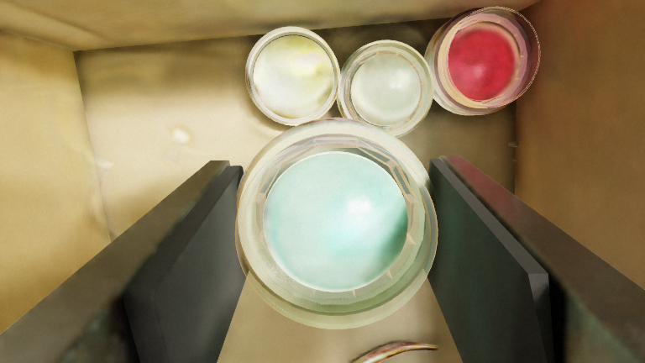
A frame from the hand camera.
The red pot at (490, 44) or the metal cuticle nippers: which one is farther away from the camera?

The metal cuticle nippers, by depth.

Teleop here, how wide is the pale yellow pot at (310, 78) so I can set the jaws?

I'd estimate 35 mm.

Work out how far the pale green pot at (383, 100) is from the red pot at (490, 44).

Best guess: 44 mm.

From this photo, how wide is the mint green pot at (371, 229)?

Probably around 34 mm.

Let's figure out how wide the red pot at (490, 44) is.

Just about 37 mm.

